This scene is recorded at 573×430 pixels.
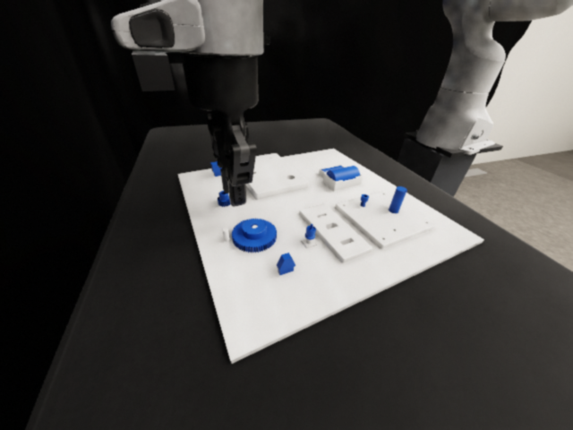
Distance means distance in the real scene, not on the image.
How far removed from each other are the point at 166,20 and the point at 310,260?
27.3cm

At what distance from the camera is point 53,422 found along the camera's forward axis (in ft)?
0.582

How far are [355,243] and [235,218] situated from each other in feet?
0.602

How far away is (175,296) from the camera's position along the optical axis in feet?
0.872

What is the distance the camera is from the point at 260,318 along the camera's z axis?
0.794 feet

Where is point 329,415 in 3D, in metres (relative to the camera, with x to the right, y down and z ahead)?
(0.034, 0.157, 0.187)

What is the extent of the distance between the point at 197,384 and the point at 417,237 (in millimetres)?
327

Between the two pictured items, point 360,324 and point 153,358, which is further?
point 360,324

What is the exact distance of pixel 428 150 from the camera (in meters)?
0.671

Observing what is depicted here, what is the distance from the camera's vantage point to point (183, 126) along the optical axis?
74.0 centimetres

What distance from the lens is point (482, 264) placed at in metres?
0.322

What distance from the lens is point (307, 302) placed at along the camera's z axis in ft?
0.849

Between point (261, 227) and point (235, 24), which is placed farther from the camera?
point (261, 227)

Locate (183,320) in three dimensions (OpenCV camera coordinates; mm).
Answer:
(-105, 108, 244)

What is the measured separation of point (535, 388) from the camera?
0.207 m

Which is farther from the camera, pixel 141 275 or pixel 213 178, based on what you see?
pixel 213 178

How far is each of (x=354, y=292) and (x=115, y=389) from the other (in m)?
0.237
